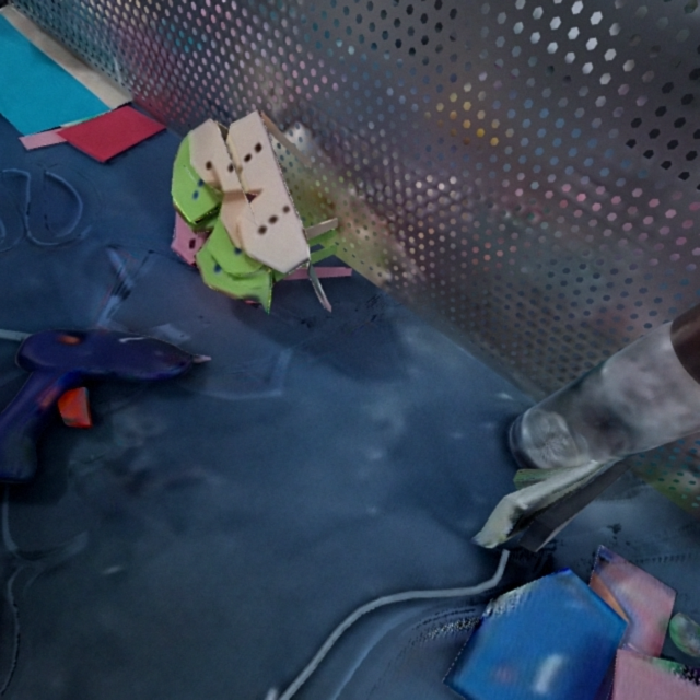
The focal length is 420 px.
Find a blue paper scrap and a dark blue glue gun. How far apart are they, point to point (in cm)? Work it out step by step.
Blue paper scrap: at (560, 617), depth ≈ 30.0 cm
Dark blue glue gun: at (46, 366), depth ≈ 29.0 cm
Gap across the image ≈ 39.9 cm
Depth gap = 30.0 − 29.0 = 1.0 cm
Total distance = √(gap across the image² + depth gap²) = √(39.9² + 1.0²) = 39.9 cm
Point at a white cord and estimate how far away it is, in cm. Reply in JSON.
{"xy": [371, 605], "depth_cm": 27.8}
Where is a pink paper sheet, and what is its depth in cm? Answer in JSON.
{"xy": [643, 609], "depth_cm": 32.6}
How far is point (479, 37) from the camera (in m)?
0.250
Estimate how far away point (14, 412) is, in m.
0.270
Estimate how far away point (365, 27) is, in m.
0.284
